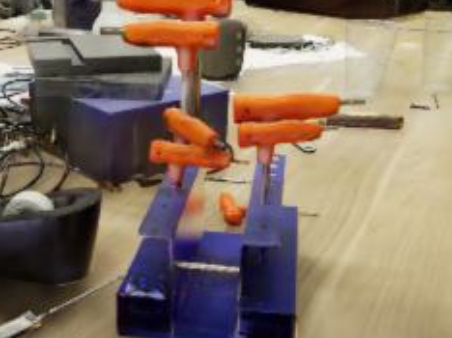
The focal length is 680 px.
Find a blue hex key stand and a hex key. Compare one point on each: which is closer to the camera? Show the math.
Blue hex key stand: pixel (194, 302), depth ≈ 52.5 cm
Hex key: pixel (281, 130), depth ≈ 46.3 cm
Depths: 46.3 < 52.5
Closer: hex key
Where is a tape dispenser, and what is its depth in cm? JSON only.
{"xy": [28, 197], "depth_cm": 54.2}
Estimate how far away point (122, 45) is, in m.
0.83
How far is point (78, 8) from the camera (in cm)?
156.3
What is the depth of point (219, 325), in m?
0.50
